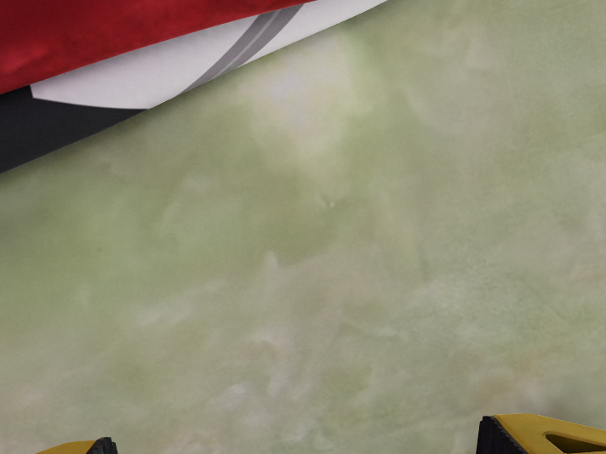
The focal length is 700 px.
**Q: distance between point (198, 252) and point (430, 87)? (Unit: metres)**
About 0.091 meters.

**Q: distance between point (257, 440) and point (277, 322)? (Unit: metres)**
About 0.037 meters.

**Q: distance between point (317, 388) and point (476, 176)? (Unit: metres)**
About 0.084 meters.

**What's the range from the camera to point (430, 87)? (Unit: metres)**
About 0.227 meters.

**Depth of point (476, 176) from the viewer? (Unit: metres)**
About 0.225 meters.

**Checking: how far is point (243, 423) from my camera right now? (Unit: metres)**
About 0.211 meters.

